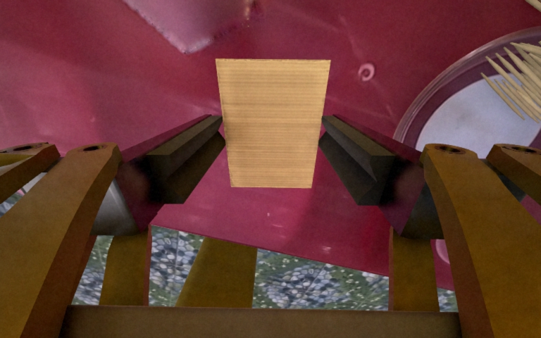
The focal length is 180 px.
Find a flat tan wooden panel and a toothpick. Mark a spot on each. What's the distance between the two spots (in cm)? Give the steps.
Flat tan wooden panel: at (254, 96), depth: about 10.9 cm
Toothpick: at (507, 78), depth: about 12.5 cm
Gap across the image: about 17.9 cm
Depth gap = 12.5 - 10.9 = 1.6 cm
Distance = sqrt(gap across the image^2 + depth gap^2) = sqrt(17.9^2 + 1.6^2) = 18.0 cm
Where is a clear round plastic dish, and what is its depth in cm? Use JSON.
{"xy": [435, 117], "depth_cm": 14.0}
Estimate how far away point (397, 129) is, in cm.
13.9
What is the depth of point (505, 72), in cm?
12.3
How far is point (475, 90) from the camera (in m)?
0.13
